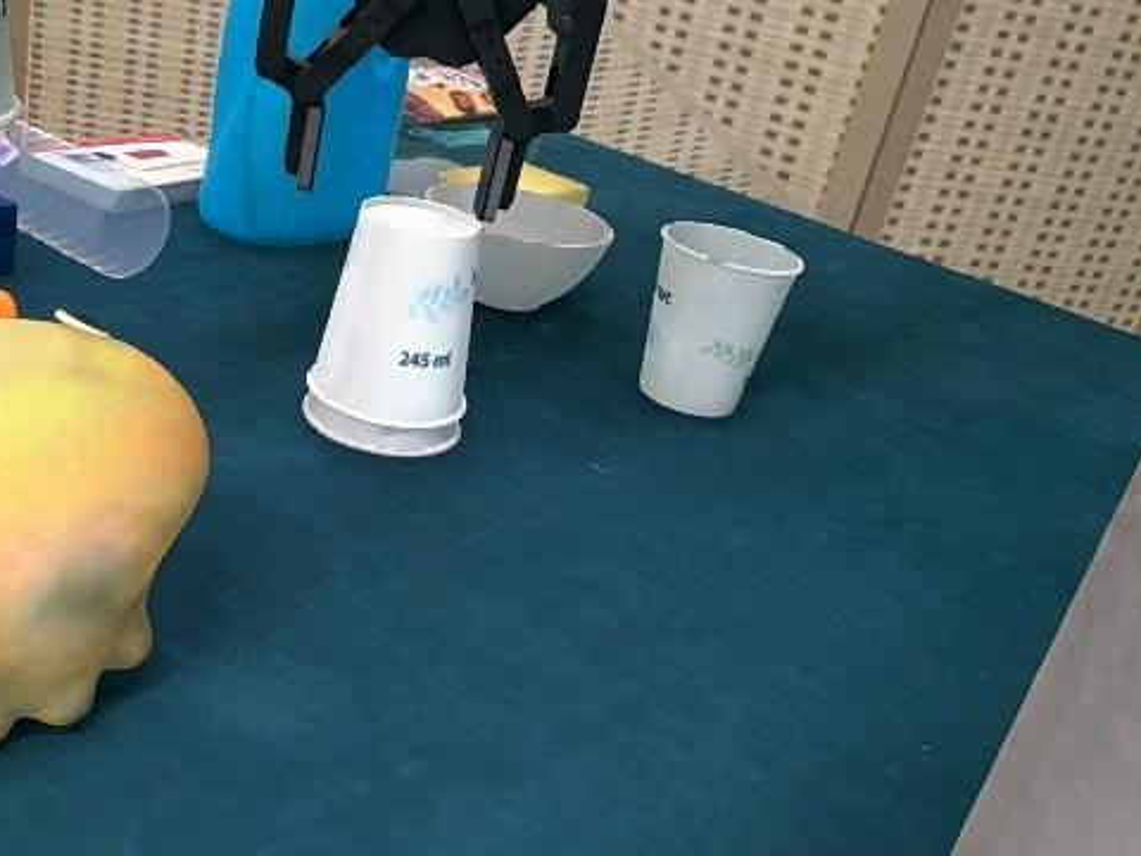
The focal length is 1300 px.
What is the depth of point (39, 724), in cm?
38.0
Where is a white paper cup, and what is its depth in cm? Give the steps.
Position in the image: (381, 298)
Endpoints: (383, 427), (404, 197)
Apparent span = sqrt((404 - 383)**2 + (427 - 197)**2) = 231 px
Real span ~ 10.7 cm
Distance = focal length * real span / apparent span = 1300 * 10.7 / 231 = 60.2 cm
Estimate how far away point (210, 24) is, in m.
1.43
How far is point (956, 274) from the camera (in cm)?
107.2
